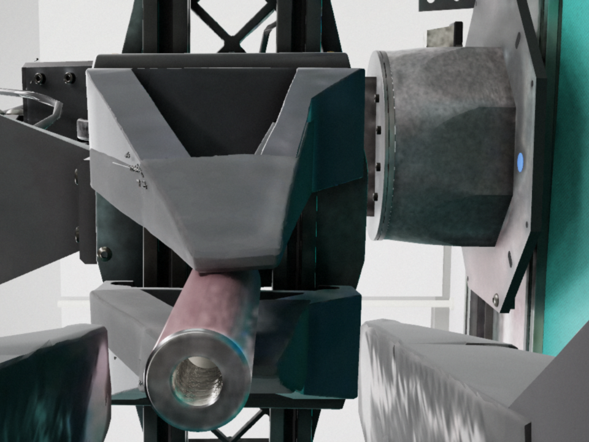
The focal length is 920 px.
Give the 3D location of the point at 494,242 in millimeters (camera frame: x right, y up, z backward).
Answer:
(127, -13, -581)

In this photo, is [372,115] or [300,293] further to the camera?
[372,115]

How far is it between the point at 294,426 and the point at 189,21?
0.325 feet

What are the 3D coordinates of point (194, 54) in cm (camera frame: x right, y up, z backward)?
(-2.2, 3.7, -20.4)

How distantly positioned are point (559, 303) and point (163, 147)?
43.4cm

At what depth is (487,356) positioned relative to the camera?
0.081m

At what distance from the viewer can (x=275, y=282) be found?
21.3 cm

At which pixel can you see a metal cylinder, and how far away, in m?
(192,389), 0.109 m

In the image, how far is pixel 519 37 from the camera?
0.527 m

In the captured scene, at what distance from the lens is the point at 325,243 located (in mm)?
242

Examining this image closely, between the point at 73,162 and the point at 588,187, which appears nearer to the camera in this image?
the point at 73,162

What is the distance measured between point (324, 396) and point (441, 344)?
11.0cm

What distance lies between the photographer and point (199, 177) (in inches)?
5.97

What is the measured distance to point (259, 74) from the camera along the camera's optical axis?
0.198 meters

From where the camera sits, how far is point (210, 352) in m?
0.102

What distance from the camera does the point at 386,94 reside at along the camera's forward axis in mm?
543

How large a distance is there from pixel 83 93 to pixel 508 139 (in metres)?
0.273

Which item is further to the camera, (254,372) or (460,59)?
(460,59)
